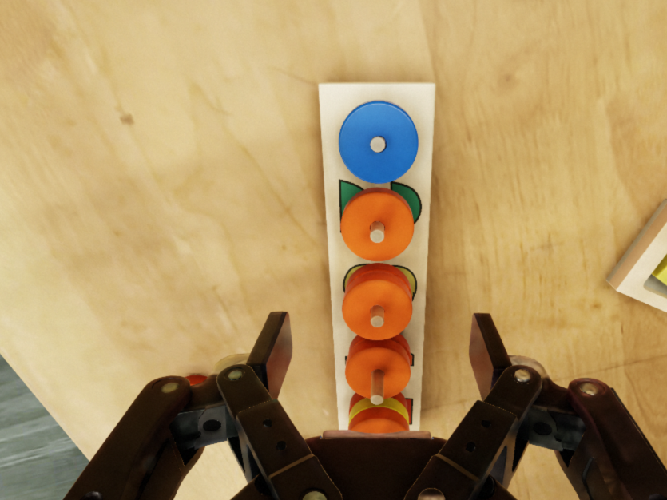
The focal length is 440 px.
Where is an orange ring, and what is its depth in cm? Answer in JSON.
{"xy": [362, 204], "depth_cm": 21.4}
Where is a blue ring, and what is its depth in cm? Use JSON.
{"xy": [394, 132], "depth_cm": 19.9}
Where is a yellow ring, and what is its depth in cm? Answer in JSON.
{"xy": [388, 402], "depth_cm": 26.1}
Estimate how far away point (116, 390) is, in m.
0.291
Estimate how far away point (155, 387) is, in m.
0.132
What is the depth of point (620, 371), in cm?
28.7
